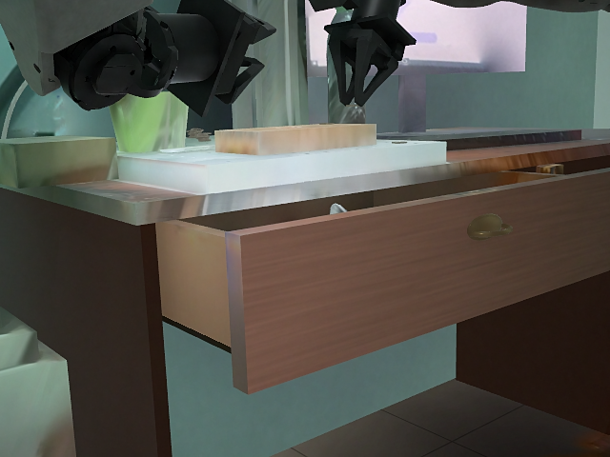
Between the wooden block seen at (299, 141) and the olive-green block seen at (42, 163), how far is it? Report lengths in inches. 11.5 inches
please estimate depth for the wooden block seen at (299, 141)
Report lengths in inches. 31.3 inches
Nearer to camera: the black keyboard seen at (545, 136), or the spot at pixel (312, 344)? the spot at pixel (312, 344)
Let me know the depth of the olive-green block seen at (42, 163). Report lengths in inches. 31.0 inches
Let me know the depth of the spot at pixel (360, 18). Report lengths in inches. 34.1 inches
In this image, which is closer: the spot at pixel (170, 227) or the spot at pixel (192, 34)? the spot at pixel (192, 34)
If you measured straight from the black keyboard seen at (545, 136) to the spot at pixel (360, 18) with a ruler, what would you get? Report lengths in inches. 19.4 inches
